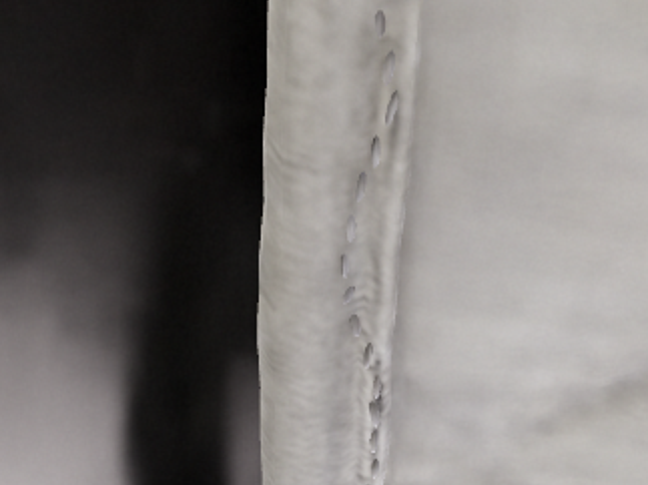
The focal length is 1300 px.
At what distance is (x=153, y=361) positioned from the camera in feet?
0.356

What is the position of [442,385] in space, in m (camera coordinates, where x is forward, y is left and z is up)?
(0.099, -0.009, -0.011)

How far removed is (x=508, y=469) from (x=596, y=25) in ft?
0.143

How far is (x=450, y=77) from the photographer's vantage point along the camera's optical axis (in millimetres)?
80

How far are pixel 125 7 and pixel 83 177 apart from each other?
0.015 m

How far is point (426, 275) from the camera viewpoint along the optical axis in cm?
9.1

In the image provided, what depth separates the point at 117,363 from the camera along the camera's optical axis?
10.8 cm

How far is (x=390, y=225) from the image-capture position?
3.44 inches

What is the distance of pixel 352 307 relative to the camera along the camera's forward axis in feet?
0.302

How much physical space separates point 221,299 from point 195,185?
12 millimetres

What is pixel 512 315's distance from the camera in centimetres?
9.3

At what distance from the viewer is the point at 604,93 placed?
0.080 metres

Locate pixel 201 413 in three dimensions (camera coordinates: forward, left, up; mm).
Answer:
(113, 11, -15)

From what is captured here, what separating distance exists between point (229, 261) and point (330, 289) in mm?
13

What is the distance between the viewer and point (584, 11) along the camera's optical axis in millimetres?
76

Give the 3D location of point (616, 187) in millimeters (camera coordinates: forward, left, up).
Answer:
(85, -19, 4)
